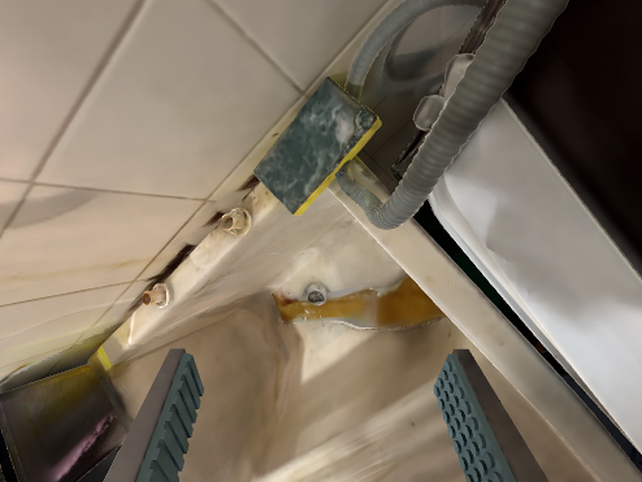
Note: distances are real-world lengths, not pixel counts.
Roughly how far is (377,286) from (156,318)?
1.204 ft

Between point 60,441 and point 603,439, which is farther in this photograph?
point 60,441

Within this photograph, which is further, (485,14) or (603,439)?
(603,439)

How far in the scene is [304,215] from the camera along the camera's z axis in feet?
1.336

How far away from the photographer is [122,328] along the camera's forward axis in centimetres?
42.1

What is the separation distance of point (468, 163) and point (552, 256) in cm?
5.4

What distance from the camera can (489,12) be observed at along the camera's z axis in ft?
0.499

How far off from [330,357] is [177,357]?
0.478 meters

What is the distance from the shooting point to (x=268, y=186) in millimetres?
292

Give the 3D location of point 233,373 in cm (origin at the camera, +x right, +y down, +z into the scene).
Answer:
(-17.9, 26.1, 59.9)

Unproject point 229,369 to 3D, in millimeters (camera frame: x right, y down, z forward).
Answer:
(-186, 253, 597)

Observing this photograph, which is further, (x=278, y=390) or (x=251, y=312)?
(x=251, y=312)

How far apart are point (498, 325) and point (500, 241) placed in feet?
0.470

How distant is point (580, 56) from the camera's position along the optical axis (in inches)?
4.54

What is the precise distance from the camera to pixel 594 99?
0.378 ft

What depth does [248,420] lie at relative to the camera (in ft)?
1.866

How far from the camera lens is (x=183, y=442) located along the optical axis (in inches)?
3.63
